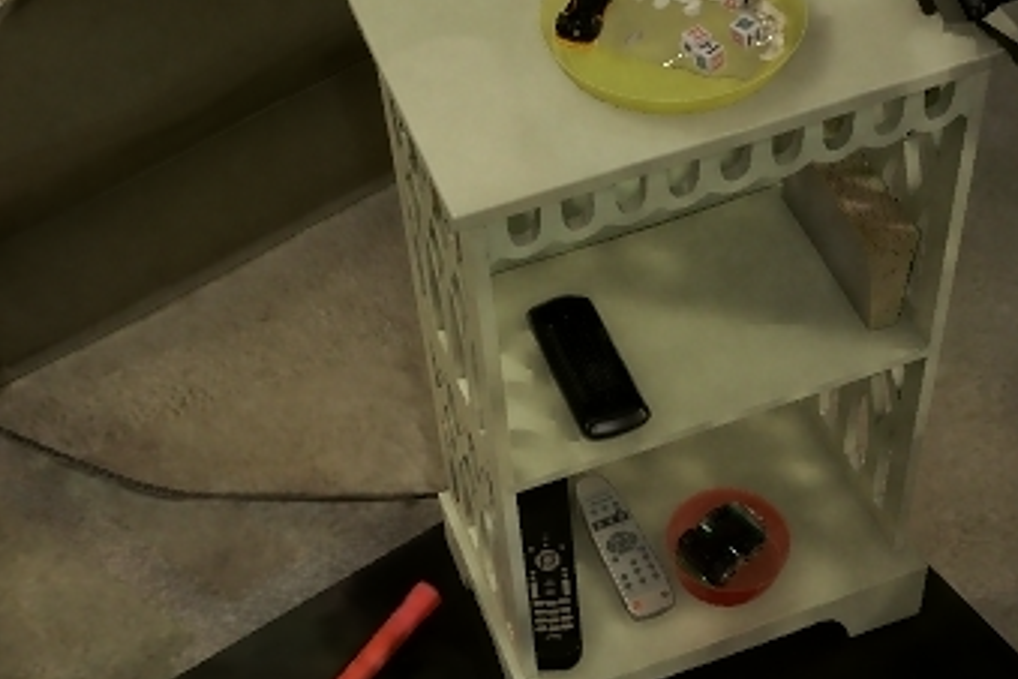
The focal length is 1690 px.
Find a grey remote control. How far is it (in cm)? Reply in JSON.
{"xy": [641, 587], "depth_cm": 163.1}
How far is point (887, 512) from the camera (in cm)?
163.3
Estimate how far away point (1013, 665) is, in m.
1.654
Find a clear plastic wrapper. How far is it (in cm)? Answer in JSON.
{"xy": [740, 31], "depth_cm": 115.9}
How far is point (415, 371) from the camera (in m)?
2.465
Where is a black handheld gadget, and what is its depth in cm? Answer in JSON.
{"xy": [593, 374], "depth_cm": 140.9}
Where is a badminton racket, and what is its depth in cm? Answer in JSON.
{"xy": [400, 626], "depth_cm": 171.1}
